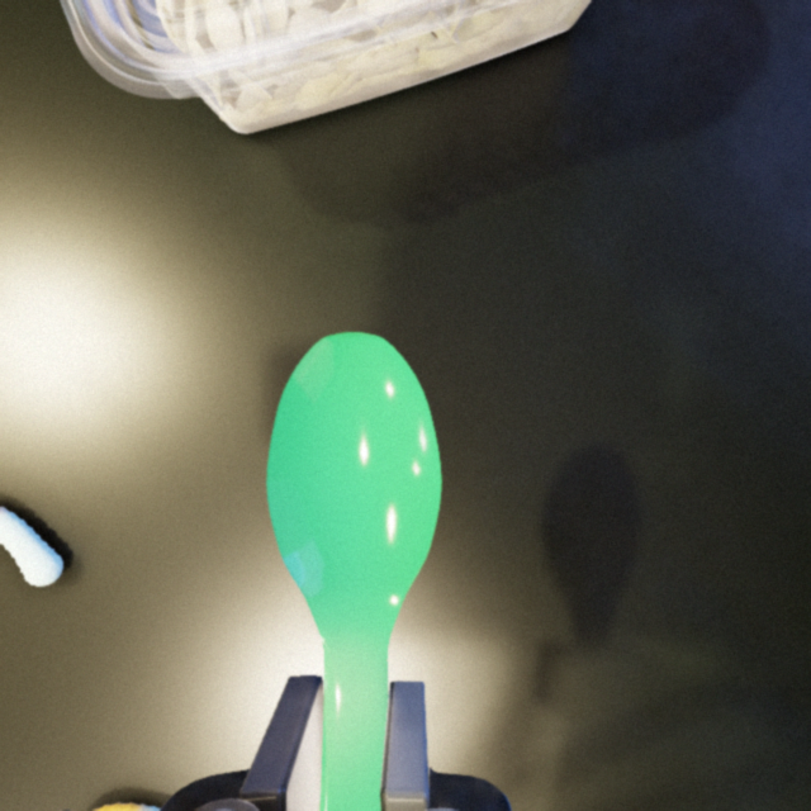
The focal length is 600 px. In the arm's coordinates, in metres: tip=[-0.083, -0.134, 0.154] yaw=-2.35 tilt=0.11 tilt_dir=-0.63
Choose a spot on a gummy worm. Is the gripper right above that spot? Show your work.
Gummy worm: at (32, 560)
Where the gripper would land: (383, 607)
Gap right in the image ~ -0.121 m
Gap up in the image ~ 0.018 m
Image right, in the arm's axes = (cos(yaw), sin(yaw)) = (cos(-2.35), sin(-2.35)) = (-0.703, -0.711)
Image up, in the arm's axes = (-sin(yaw), cos(yaw)) = (0.711, -0.703)
Move = gap right * image right + gap up * image up = -0.121 * (-0.703, -0.711) + 0.018 * (0.711, -0.703) = (0.098, 0.073) m
New position = tip + move = (-0.083, -0.134) + (0.098, 0.073) = (0.015, -0.061) m
Length of the move = sqrt(0.098**2 + 0.073**2) = 0.122 m
Lined up (within 0.02 m)? 0.122 >= 0.02, so no
